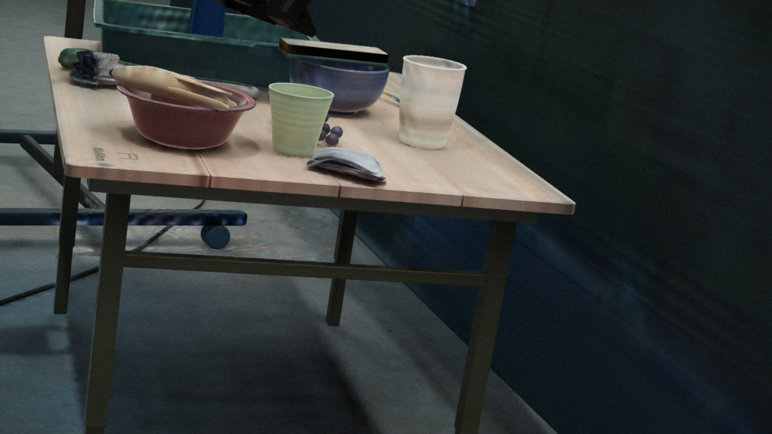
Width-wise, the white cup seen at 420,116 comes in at 0.08 metres.
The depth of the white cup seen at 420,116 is 1.76 metres.
